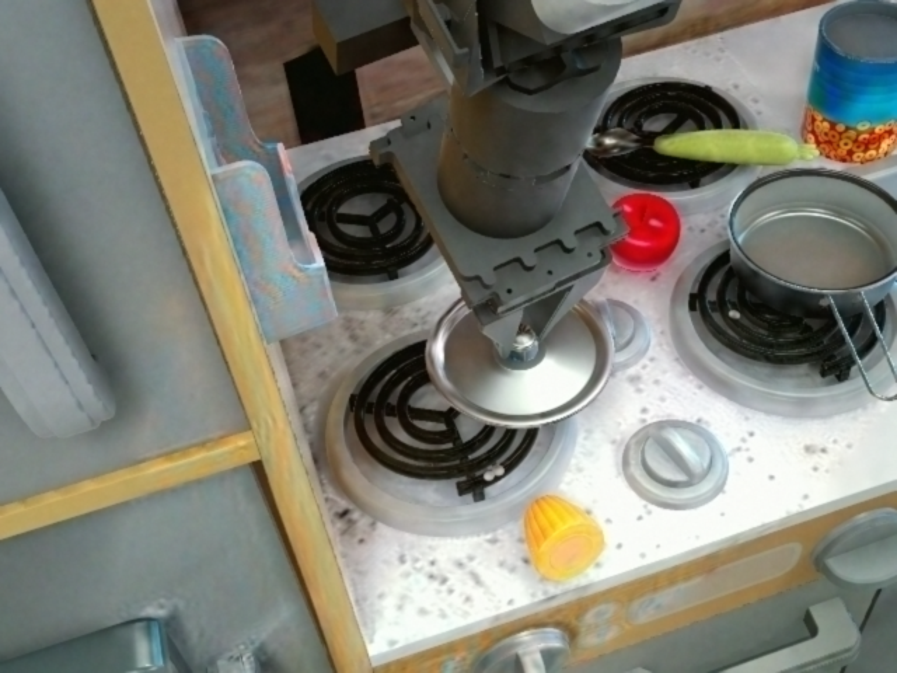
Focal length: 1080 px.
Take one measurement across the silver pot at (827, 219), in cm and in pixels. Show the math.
Physical span ≈ 7.9 cm
Edges: (741, 284), (892, 284)
Span in pixels = 892 − 741 = 151 px
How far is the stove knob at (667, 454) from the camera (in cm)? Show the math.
Physical span ≈ 3.5 cm
Edges: (642, 448), (710, 465)
Span in pixels = √((710 − 642)² + (465 − 448)²) = 70 px
Distance = focal length × physical span ÷ span in pixels = 1080 × 3.5 ÷ 70 = 54.0 cm
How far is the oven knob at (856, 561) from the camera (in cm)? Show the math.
Physical span ≈ 3.6 cm
Edges: (856, 526), (856, 591)
Span in pixels = 591 − 526 = 65 px
Distance = focal length × physical span ÷ span in pixels = 1080 × 3.6 ÷ 65 = 59.8 cm
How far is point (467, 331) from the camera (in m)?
0.570
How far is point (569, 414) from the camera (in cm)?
52.9
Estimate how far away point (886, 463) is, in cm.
55.2
